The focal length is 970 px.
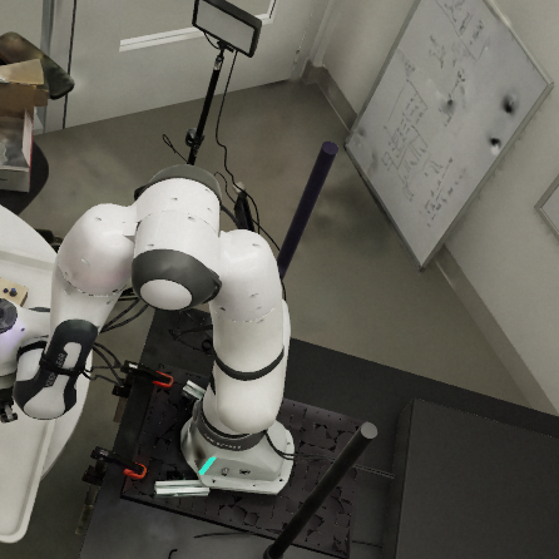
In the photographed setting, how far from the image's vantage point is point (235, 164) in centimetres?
345.8

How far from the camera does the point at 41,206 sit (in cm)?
316.0

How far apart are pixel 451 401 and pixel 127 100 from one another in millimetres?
1803

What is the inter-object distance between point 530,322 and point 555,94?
0.743 m

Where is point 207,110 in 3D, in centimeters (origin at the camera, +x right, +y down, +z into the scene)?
(-16.6, -38.7, 225.6)

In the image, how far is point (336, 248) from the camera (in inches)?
132.37

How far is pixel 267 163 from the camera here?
3499 mm

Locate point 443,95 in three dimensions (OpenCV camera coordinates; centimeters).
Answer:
(51.8, -58.0, 310.0)

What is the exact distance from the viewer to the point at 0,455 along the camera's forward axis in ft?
6.278

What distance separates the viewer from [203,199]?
4.380 ft

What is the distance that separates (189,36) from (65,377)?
6.718 feet

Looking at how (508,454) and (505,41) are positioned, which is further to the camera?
(505,41)

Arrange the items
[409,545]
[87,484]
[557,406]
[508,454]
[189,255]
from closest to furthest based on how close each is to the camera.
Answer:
[189,255] → [409,545] → [508,454] → [87,484] → [557,406]

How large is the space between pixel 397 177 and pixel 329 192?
10.24 inches

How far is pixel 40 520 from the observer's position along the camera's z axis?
259.6 centimetres

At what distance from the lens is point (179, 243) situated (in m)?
1.278

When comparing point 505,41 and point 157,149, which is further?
point 157,149
